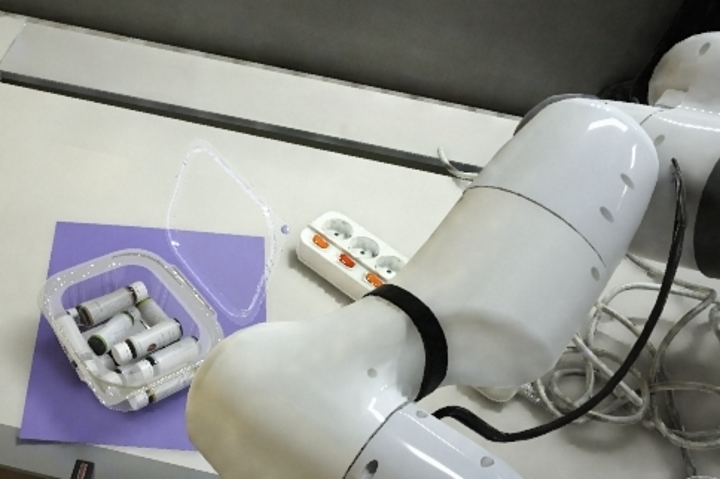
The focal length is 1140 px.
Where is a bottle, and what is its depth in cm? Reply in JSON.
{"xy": [107, 310], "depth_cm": 126.5}
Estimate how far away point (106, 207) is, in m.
1.455
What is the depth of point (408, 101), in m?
1.696
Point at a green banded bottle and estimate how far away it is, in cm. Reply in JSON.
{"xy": [133, 314], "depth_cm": 128.4}
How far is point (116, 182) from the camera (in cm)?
149.4
